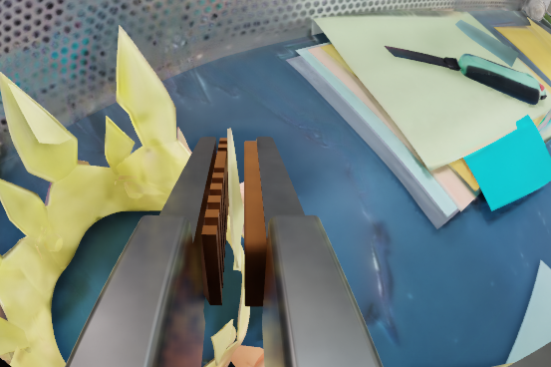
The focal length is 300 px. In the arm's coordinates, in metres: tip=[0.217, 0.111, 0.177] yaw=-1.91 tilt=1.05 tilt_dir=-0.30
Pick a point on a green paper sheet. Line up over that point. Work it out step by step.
Green paper sheet: pixel (450, 125)
Going straight down, the gripper lands at: (254, 274)
Offset right in the picture ≈ 0.181 m
Offset up in the picture ≈ 0.113 m
Picture right, in the arm's axes = (cos(yaw), sin(yaw)) = (cos(-1.91), sin(-1.91)) = (-0.333, -0.943)
Picture up, in the arm's axes = (-sin(yaw), cos(yaw)) = (0.943, -0.333)
Move = offset right * picture right + offset up * picture up = 0.181 * (-0.333, -0.943) + 0.113 * (0.943, -0.333) = (0.046, -0.208) m
Goal = tip + move = (0.217, 0.111) + (0.046, -0.208) = (0.263, -0.097) m
Distance to move = sqrt(0.046^2 + (-0.208)^2) = 0.213 m
Lined up to begin with (within 0.02 m)? 0.213 >= 0.02, so no
